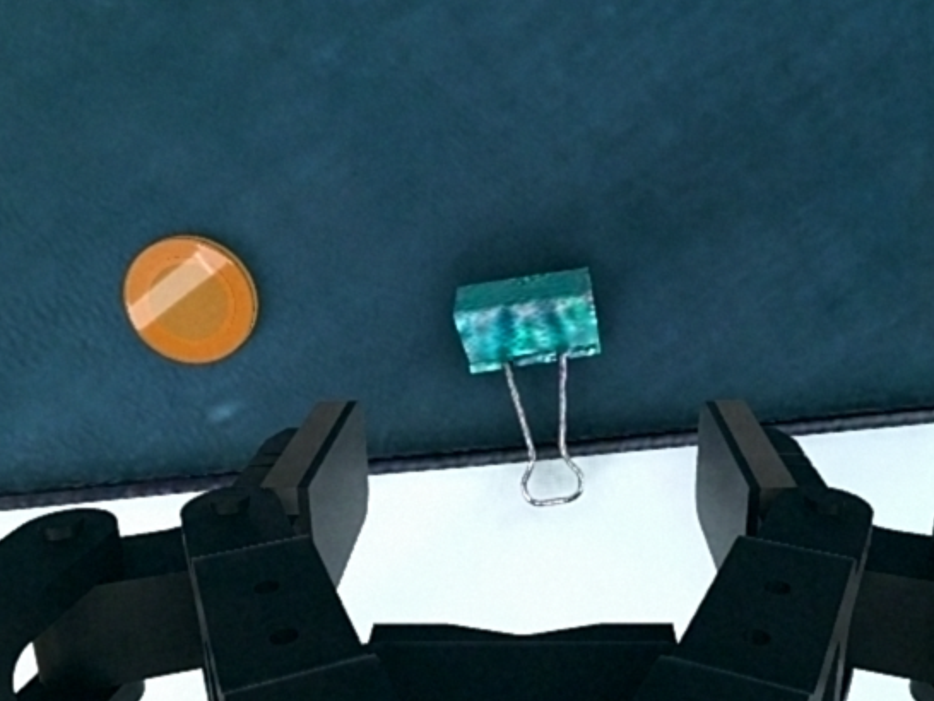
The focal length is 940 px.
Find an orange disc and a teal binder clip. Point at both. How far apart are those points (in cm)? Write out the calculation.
Orange disc: at (173, 301), depth: about 22.0 cm
Teal binder clip: at (496, 332), depth: about 21.9 cm
Offset across the image: about 7.6 cm
Depth offset = 22.0 - 21.9 = 0.1 cm
Straight-line distance = sqrt(offset across the image^2 + depth offset^2) = sqrt(7.6^2 + 0.1^2) = 7.6 cm
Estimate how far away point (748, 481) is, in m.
0.127
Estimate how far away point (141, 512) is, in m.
0.241
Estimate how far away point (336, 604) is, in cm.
8.8
